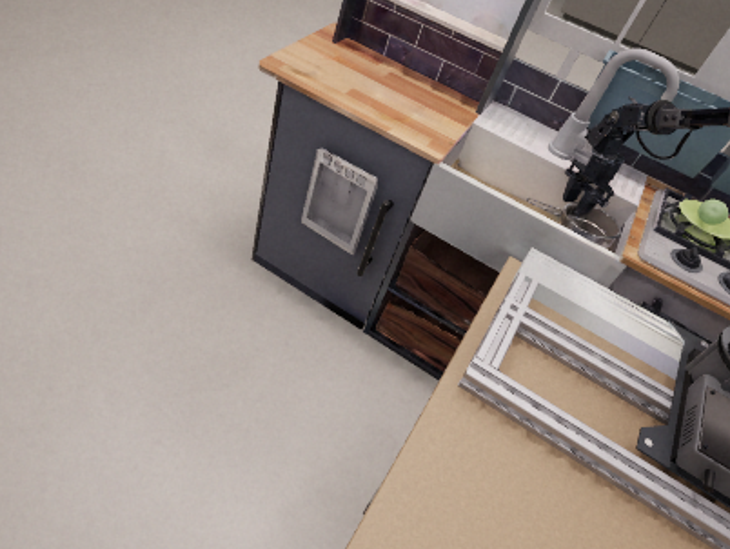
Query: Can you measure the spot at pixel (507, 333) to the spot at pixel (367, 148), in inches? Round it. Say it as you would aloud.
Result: nineteen inches
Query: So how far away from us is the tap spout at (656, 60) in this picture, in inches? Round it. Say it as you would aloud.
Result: thirty-five inches
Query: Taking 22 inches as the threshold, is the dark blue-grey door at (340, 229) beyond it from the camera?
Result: yes
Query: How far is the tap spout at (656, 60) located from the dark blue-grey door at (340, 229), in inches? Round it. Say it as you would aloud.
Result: twenty-five inches
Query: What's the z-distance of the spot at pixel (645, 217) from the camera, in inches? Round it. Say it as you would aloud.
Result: thirty-nine inches
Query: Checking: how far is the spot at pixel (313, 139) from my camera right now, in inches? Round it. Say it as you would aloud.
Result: forty-three inches
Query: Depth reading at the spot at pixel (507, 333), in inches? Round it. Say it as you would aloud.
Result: twenty-eight inches
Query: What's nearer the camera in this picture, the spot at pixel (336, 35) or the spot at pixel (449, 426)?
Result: the spot at pixel (449, 426)
